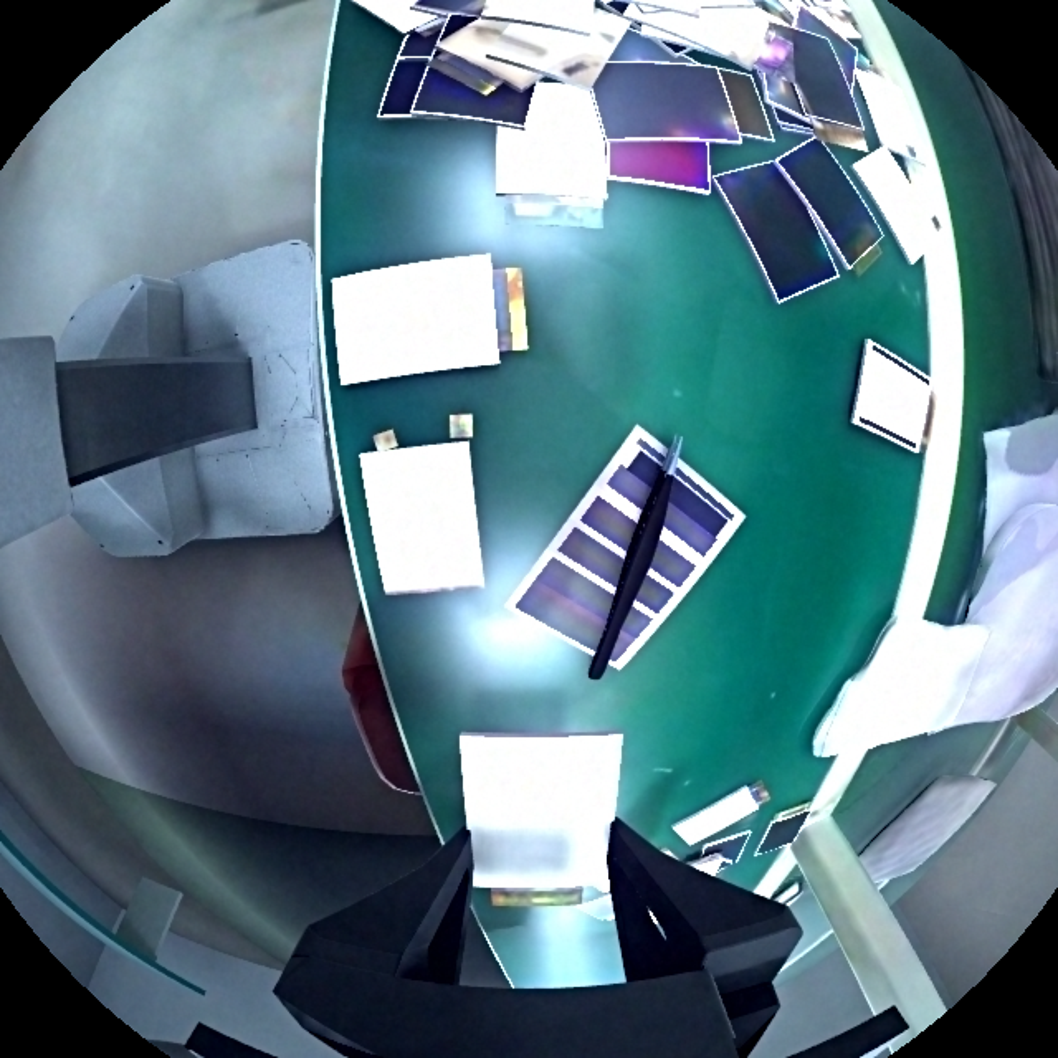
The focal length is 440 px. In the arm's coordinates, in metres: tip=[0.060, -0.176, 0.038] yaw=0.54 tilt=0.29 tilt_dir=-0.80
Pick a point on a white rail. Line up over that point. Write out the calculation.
White rail: at (938, 470)
Spot straight below the gripper: (522, 667)
Gap right in the picture ≈ 0.257 m
Gap up in the picture ≈ 0.105 m
Picture right, in the arm's axes = (cos(yaw), sin(yaw)) = (cos(0.54), sin(0.54)) = (0.858, 0.514)
Picture up, in the arm's axes = (-sin(yaw), cos(yaw)) = (-0.514, 0.858)
Move = gap right * picture right + gap up * picture up = 0.257 * (0.858, 0.514) + 0.105 * (-0.514, 0.858) = (0.167, 0.222) m
Target = tip + move = (0.060, -0.176) + (0.167, 0.222) = (0.227, 0.046) m
Length of the move = sqrt(0.167^2 + 0.222^2) = 0.278 m
Already lined up (within 0.02 m)? 0.278 >= 0.02, so no
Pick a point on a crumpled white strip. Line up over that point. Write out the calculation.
Crumpled white strip: at (934, 683)
Spot straight below the gripper: (522, 667)
Gap right in the picture ≈ 0.315 m
Gap up in the picture ≈ -0.054 m
Picture right, in the arm's axes = (cos(yaw), sin(yaw)) = (cos(0.54), sin(0.54)) = (0.858, 0.514)
Picture up, in the arm's axes = (-sin(yaw), cos(yaw)) = (-0.514, 0.858)
Move = gap right * picture right + gap up * picture up = 0.315 * (0.858, 0.514) + (-0.054) * (-0.514, 0.858) = (0.298, 0.116) m
Target = tip + move = (0.060, -0.176) + (0.298, 0.116) = (0.358, -0.060) m
Length of the move = sqrt(0.298^2 + 0.116^2) = 0.320 m
Already lined up (within 0.02 m)? 0.320 >= 0.02, so no
